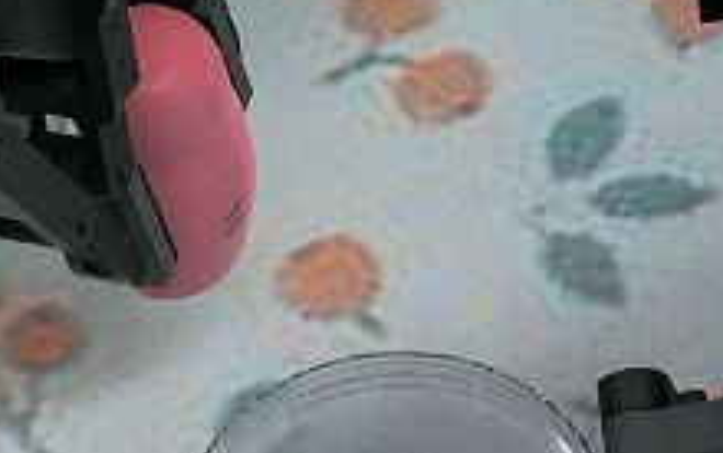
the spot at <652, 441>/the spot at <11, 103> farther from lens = the spot at <11, 103>
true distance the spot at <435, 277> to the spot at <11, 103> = 0.182 meters
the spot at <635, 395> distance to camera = 0.830 meters
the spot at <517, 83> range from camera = 1.217 meters
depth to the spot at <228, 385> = 1.173 meters
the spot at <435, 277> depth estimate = 1.187 meters
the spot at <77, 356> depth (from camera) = 1.180 meters
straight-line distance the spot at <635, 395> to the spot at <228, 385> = 0.351 meters
